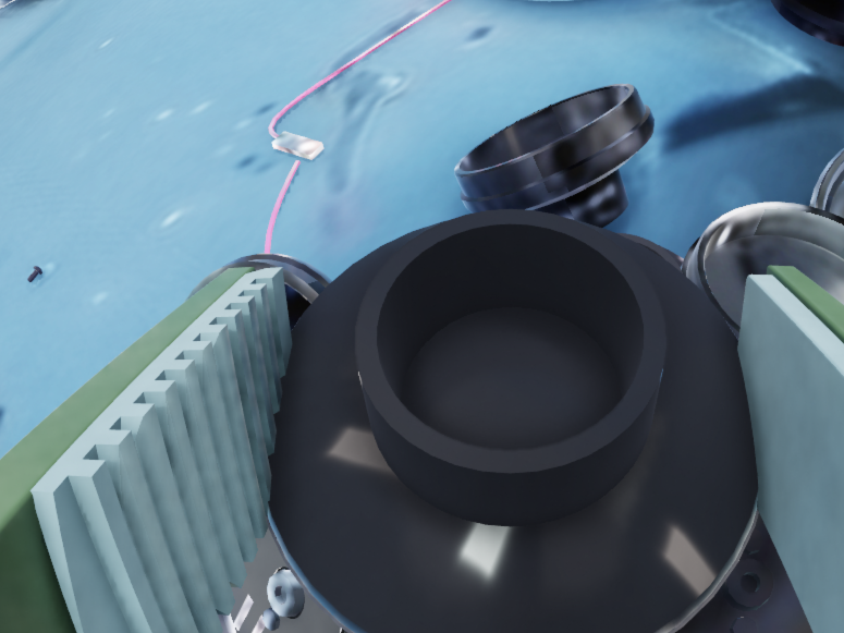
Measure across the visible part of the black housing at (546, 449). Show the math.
Physical size ≈ 5.4 cm
Endpoints: (275, 440), (755, 457)
Size in the image = √((755 − 275)² + (457 − 440)²) = 480 px
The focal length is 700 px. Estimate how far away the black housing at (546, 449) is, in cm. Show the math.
Depth = focal length × physical size / size in the image = 700 × 5.4 / 480 = 7.9 cm
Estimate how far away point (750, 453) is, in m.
0.07
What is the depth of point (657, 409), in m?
0.07
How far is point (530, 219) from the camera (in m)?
0.07
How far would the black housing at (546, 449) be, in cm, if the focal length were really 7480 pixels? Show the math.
Depth = focal length × physical size / size in the image = 7480 × 5.4 / 480 = 84.2 cm
